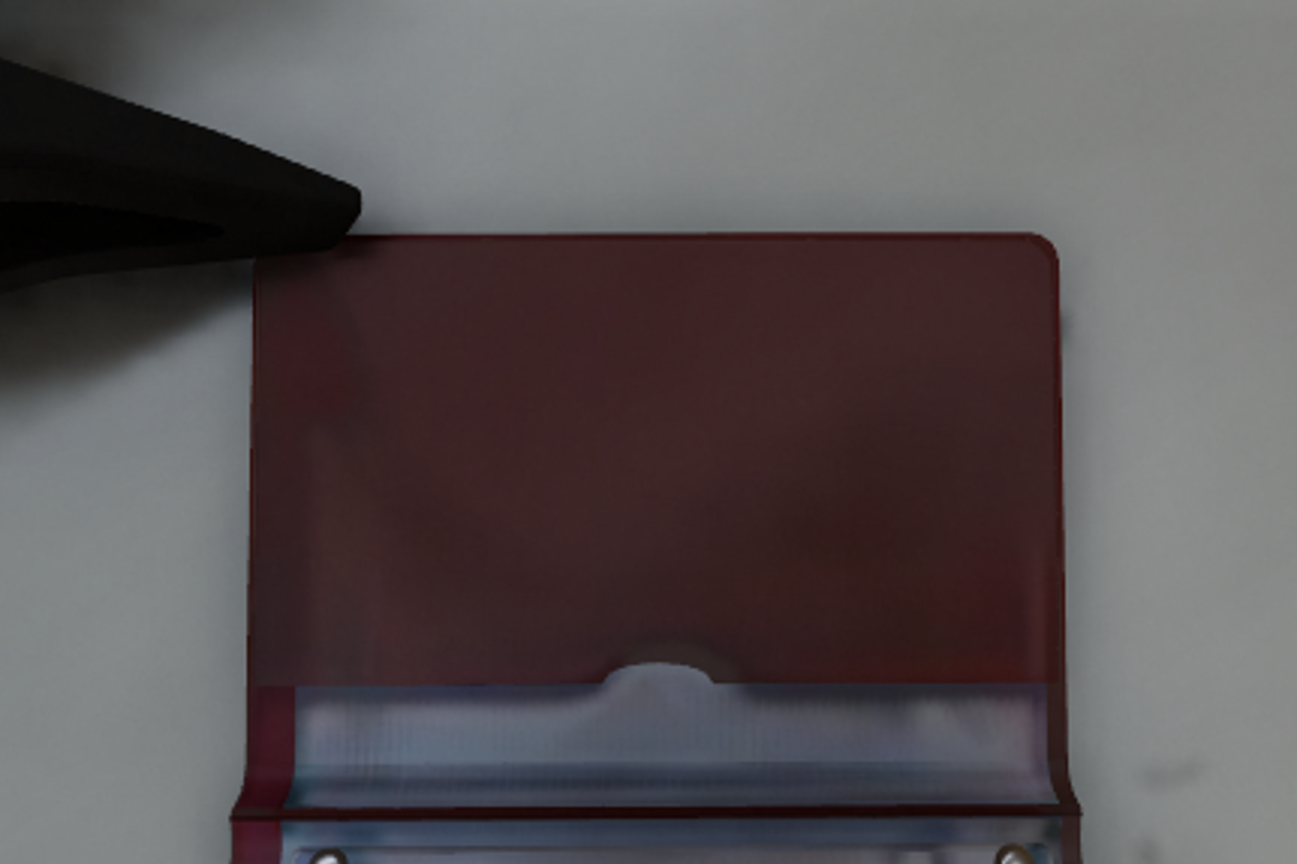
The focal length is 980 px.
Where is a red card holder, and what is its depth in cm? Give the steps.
Position in the image: (618, 477)
Edges: (246, 692), (1068, 692)
Size in the image = 1068 - 246 = 822 px
True size ≈ 10.7 cm
Depth = focal length · true size / size in the image = 980 · 10.7 / 822 = 12.8 cm
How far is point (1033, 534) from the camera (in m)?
0.129
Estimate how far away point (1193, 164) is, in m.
0.136
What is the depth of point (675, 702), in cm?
12.8
